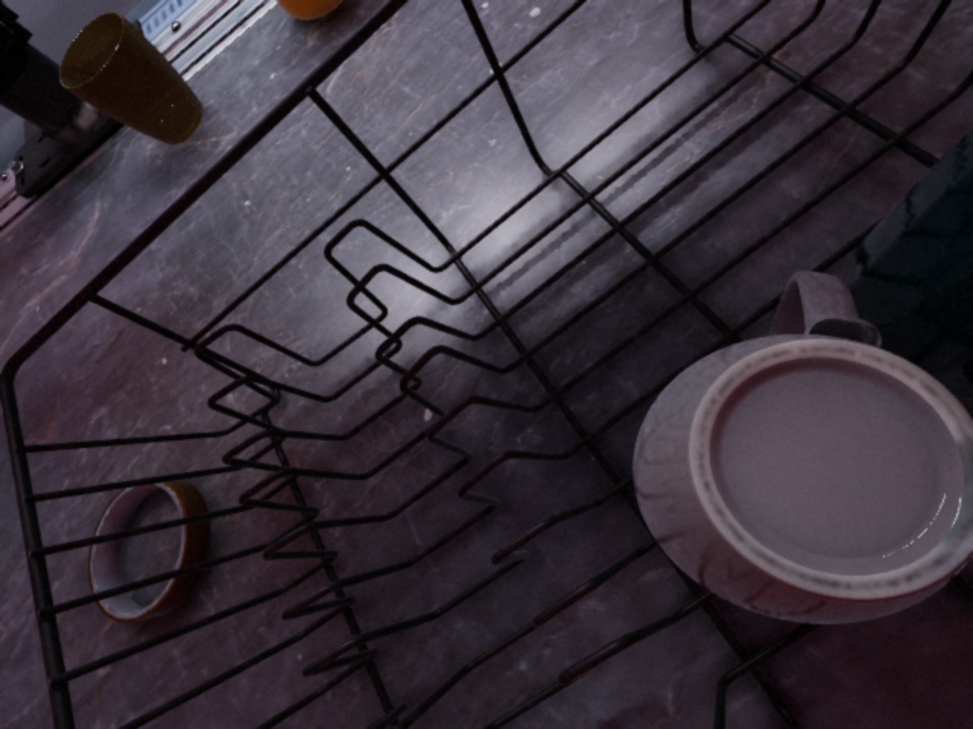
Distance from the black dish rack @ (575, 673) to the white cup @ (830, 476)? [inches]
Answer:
Best guess: 3.7 inches.
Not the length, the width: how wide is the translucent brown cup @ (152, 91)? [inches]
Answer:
The translucent brown cup @ (152, 91): about 2.6 inches.
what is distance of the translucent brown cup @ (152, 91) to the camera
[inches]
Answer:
It's roughly 15.3 inches from the lens.
